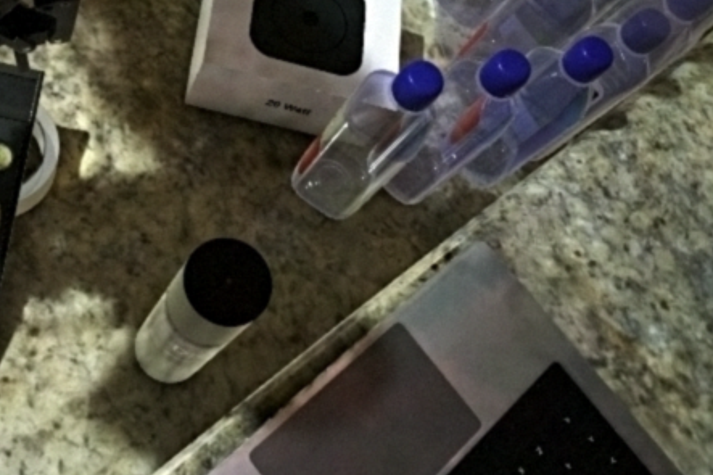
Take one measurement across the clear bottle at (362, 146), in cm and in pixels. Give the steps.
True size ≈ 6.2 cm
Edge pixels: (330, 120), (395, 173)
Size in the image = sqrt((395 - 330)^2 + (173 - 120)^2) = 84 px
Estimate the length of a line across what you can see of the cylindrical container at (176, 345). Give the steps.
True size ≈ 4.8 cm
Edge pixels: (146, 318), (200, 367)
Size in the image = sqrt((200 - 146)^2 + (367 - 318)^2) = 73 px
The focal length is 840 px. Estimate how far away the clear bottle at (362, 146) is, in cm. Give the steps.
Distance from the camera = focal length * true size / size in the image = 840 * 6.2 / 84 = 62.0 cm
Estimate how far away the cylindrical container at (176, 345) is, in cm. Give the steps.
Distance from the camera = focal length * true size / size in the image = 840 * 4.8 / 73 = 55.2 cm
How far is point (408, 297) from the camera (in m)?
0.56
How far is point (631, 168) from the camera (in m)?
0.66
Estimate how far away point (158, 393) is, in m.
0.60
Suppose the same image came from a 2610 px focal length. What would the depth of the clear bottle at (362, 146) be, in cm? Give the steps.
Distance from the camera = focal length * true size / size in the image = 2610 * 6.2 / 84 = 192.6 cm
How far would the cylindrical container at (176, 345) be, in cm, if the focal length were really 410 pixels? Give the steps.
Distance from the camera = focal length * true size / size in the image = 410 * 4.8 / 73 = 27.0 cm
